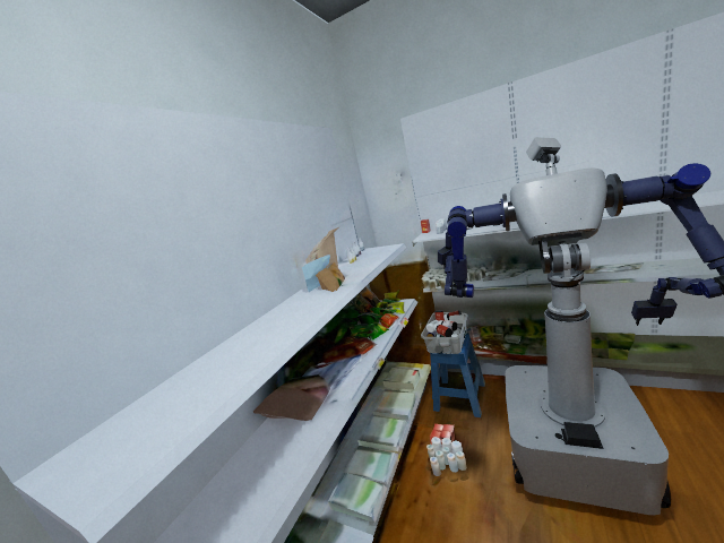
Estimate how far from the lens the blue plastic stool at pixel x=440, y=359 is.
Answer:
around 1.93 metres
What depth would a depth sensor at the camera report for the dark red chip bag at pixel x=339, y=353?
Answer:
around 1.56 metres
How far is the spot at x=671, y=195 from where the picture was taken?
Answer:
around 1.13 metres
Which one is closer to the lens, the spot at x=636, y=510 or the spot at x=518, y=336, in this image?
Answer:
the spot at x=636, y=510
